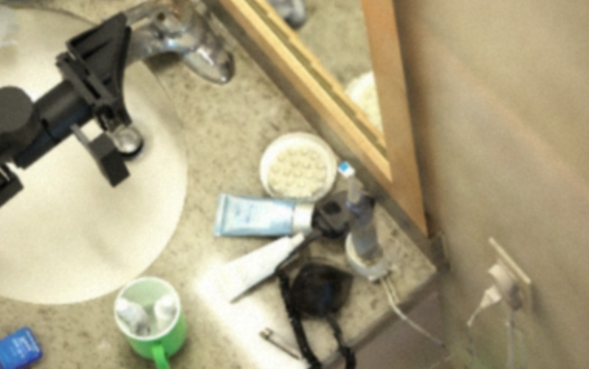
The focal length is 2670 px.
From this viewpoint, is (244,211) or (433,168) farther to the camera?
(244,211)

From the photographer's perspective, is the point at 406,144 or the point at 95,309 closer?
the point at 406,144

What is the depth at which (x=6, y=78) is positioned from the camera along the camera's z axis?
3397 mm

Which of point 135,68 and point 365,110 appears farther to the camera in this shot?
point 135,68

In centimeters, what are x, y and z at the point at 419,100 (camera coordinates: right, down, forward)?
(12.8, -8.6, 273.5)

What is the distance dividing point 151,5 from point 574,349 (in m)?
0.667

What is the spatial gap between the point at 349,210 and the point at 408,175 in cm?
9.4

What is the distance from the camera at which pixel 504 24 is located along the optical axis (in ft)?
7.488

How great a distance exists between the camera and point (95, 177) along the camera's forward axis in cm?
336.4

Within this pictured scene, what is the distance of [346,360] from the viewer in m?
3.110

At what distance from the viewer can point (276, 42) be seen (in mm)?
3096

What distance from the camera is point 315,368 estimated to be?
3086 millimetres

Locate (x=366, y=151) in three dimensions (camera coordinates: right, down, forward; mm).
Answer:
(82, -38, 3038)

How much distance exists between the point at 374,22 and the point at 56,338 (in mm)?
734

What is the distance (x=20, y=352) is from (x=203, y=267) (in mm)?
237

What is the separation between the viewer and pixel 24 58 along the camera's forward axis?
3.397m

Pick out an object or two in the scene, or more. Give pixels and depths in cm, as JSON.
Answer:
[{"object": "faucet", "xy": [171, 8], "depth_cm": 316.0}]

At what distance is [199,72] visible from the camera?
3236 millimetres
